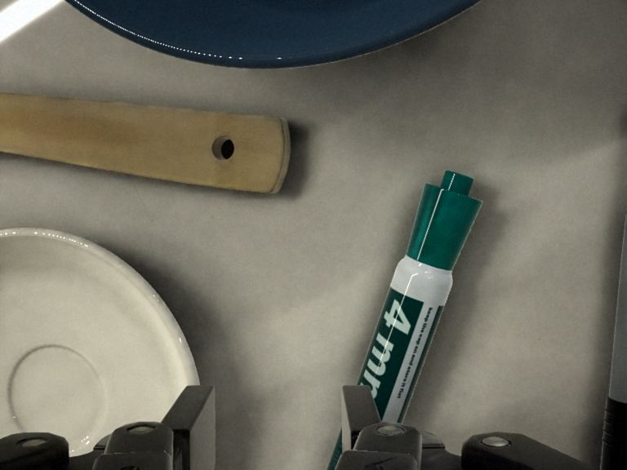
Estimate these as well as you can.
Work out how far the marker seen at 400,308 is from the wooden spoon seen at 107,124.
roughly 11.4 centimetres
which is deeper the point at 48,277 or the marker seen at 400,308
The point at 48,277, I'd say.
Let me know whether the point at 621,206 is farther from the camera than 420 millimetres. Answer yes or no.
no
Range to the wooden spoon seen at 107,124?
I'd estimate 23.4 centimetres.
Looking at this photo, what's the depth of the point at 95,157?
Estimated at 23.6 centimetres.
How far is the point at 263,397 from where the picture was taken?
I'd estimate 23.7 centimetres.
